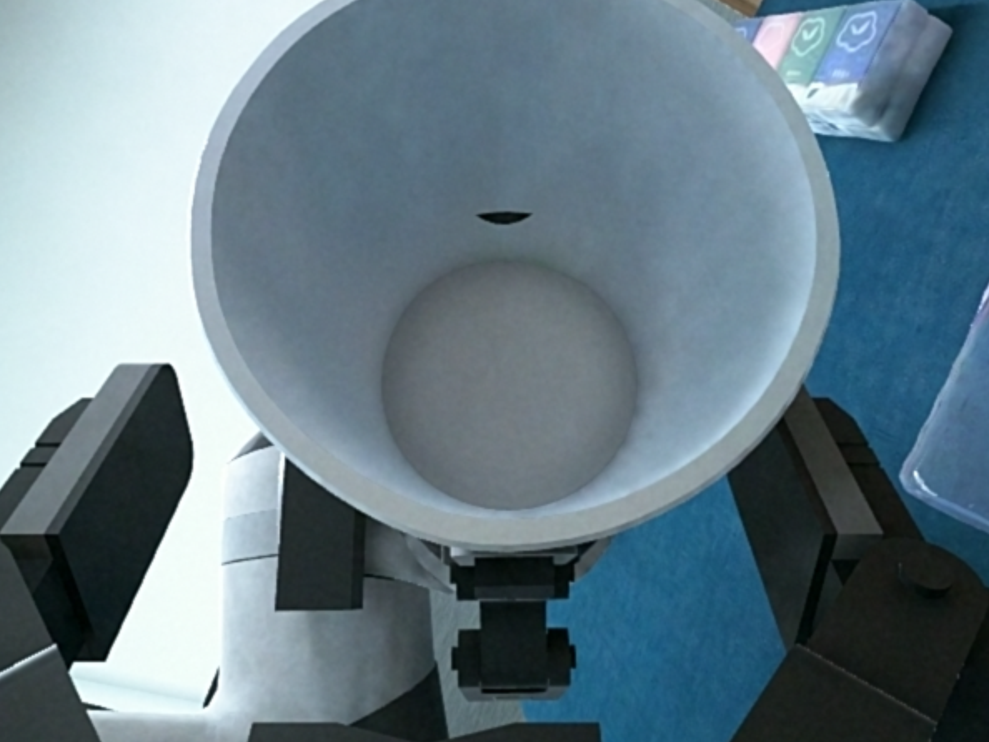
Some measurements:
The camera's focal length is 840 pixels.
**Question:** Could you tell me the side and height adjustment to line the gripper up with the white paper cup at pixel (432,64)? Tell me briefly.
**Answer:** 0.3 centimeters left and 4.9 centimeters up, then it's aligned.

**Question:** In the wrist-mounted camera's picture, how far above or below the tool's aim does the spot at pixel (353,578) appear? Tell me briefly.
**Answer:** Nudge it 14.1 centimeters down.

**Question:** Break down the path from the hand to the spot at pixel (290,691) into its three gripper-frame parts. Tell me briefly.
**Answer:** Estimate: 7.8 centimeters left, 22.3 centimeters down and 10.3 centimeters forward.

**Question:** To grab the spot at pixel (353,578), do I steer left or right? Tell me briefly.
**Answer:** That's left.

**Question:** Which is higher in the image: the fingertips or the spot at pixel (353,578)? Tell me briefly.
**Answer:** The fingertips are higher in the image.

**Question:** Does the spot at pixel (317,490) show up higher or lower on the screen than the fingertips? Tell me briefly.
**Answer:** The spot at pixel (317,490) is lower in the image.

